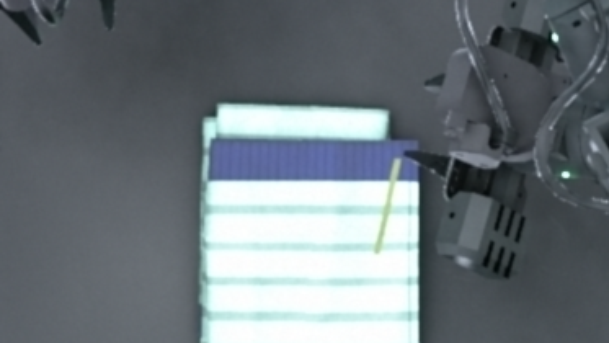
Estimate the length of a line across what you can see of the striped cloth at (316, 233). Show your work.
Physical size ≈ 15.7 cm
Endpoints: (201, 231), (417, 236)
Size in pixels = √((417 − 201)² + (236 − 231)²) = 216 px
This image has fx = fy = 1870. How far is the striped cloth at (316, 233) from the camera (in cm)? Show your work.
Distance = focal length × physical size ÷ size in pixels = 1870 × 15.7 ÷ 216 = 135.9 cm
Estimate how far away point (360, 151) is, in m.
1.38
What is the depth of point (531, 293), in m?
1.40
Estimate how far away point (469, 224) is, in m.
1.13
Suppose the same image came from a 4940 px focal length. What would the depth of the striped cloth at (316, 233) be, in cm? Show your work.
Distance = focal length × physical size ÷ size in pixels = 4940 × 15.7 ÷ 216 = 359.1 cm
